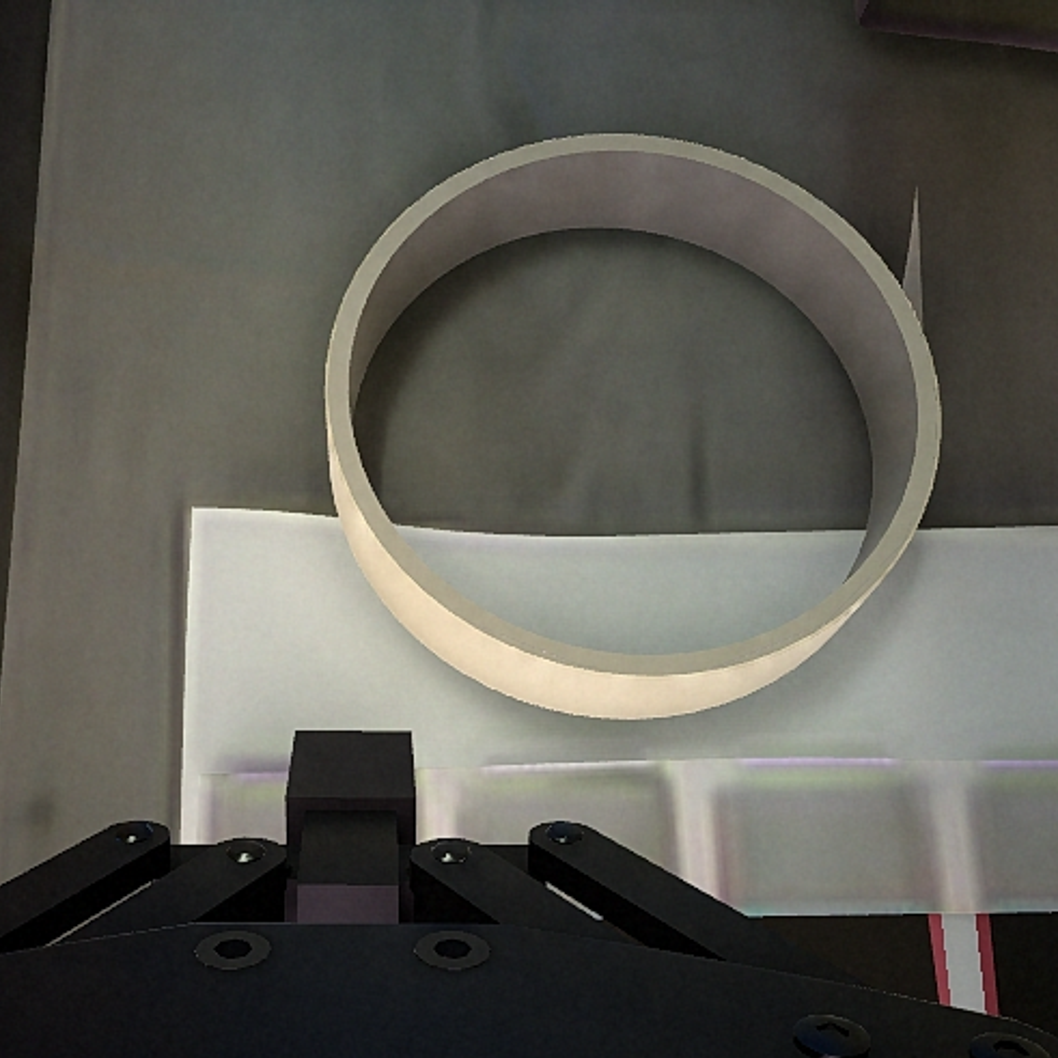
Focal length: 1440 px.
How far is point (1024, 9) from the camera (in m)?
0.225
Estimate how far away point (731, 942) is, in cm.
10.5
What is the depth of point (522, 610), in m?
0.206
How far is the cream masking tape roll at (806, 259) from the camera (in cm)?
20.2
